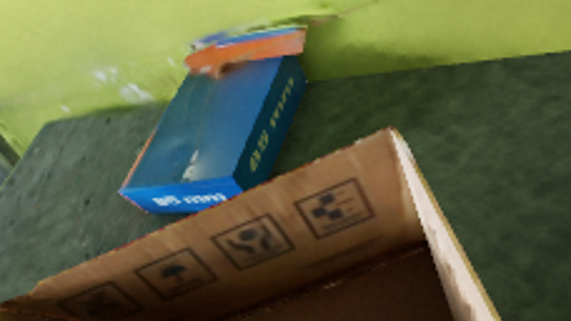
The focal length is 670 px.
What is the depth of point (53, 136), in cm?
105.7
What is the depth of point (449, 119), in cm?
72.7
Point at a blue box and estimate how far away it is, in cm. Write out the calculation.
Location: (209, 139)
Endpoints: (179, 212), (271, 27)
Span in the image = √((271 − 179)² + (212 − 27)²) = 207 px
Actual span ≈ 24.8 cm
Depth = focal length × actual span ÷ span in the image = 670 × 24.8 ÷ 207 = 80.3 cm
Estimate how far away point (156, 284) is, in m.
0.447
